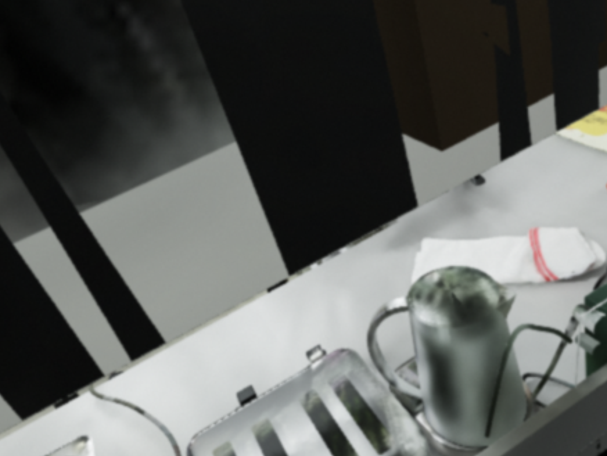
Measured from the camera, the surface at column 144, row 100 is 25.0 inches away.
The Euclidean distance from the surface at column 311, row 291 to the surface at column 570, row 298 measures 20.3 inches.
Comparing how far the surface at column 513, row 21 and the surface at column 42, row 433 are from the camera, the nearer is the surface at column 513, row 21.
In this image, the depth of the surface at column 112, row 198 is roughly 26.3 inches.
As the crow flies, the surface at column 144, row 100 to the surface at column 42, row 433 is 31.1 inches.
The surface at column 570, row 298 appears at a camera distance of 38.6 inches.
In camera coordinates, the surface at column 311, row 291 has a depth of 47.6 inches.
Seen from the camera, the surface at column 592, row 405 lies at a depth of 28.5 inches.
